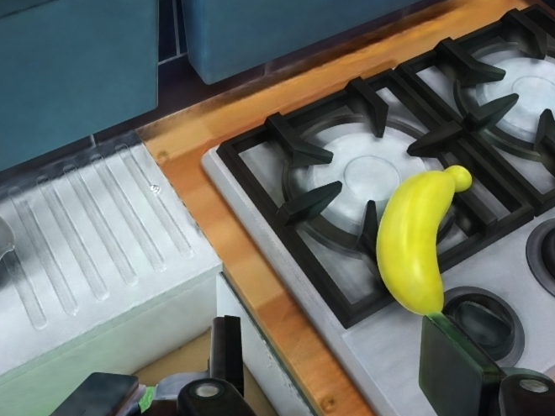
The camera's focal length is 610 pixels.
> Depth-wise, which is further back, the spot at pixel 489,148 or the spot at pixel 76,336?
The spot at pixel 489,148.
> distance camera the yellow banana at 411,289
Answer in cm. A rough figure will do.
29 cm.
> quick check: the spot at pixel 150,384 or the spot at pixel 27,44 closer to cam?
The spot at pixel 27,44.
> How far back from the lens is the spot at pixel 108,361 in cm? A rough figure will do.
38 cm.
